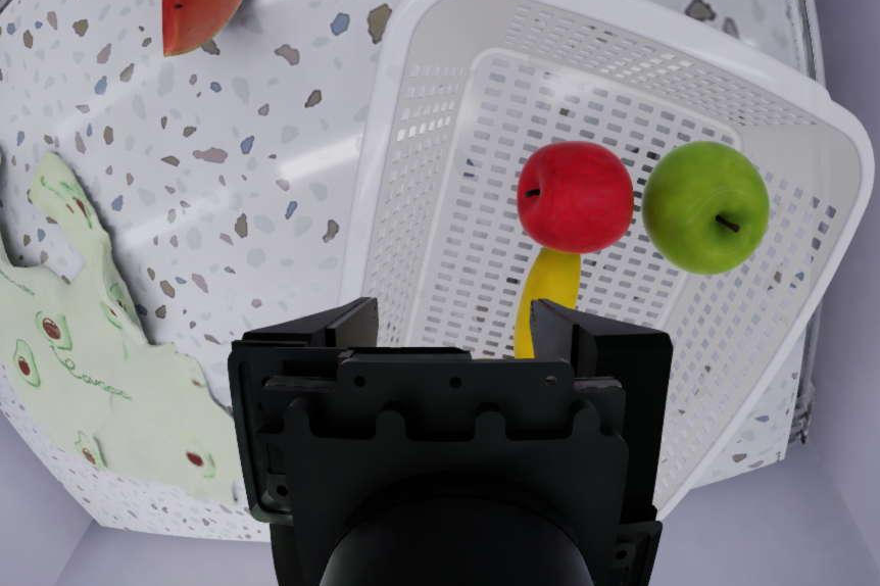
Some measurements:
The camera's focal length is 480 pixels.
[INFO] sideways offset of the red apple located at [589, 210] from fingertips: right: 2.7in
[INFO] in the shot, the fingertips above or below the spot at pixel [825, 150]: below
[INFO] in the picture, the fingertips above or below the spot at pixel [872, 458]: above
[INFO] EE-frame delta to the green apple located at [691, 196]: right: 4.9in / up: 2.5in / forward: 1.8in
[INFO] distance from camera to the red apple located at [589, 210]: 9.6in
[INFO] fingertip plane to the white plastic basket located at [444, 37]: 1.2in
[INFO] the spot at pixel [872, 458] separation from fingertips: 17.3in
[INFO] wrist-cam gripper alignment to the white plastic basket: left: 0.2in / up: 5.4in
